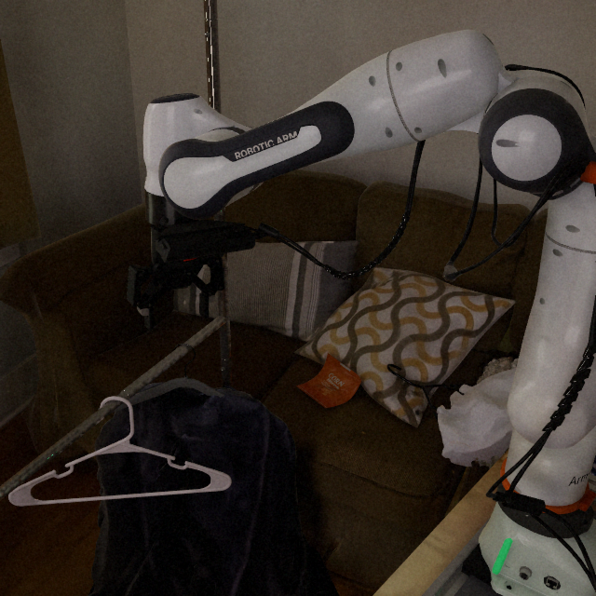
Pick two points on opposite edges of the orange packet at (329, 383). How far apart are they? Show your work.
Physical span ~ 12.7 cm
Edge pixels: (316, 401), (344, 365)
Span in pixels = sqrt((344 - 316)**2 + (401 - 365)**2) = 46 px
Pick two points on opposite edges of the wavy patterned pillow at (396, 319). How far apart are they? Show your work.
Physical span ~ 36.9 cm
Edge pixels: (358, 289), (457, 367)
Span in pixels = sqrt((457 - 358)**2 + (367 - 289)**2) = 126 px
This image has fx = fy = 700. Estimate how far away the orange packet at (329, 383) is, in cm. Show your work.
Depth = focal length * physical span / span in pixels = 700 * 12.7 / 46 = 193.3 cm
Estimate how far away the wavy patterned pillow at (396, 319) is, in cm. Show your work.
Depth = focal length * physical span / span in pixels = 700 * 36.9 / 126 = 205.0 cm
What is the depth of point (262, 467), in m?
1.46
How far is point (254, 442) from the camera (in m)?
1.44
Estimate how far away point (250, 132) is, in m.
0.81
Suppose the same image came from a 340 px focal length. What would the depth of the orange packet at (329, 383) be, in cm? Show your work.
Depth = focal length * physical span / span in pixels = 340 * 12.7 / 46 = 93.9 cm
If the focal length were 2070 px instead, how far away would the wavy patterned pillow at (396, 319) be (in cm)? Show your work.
Depth = focal length * physical span / span in pixels = 2070 * 36.9 / 126 = 606.2 cm
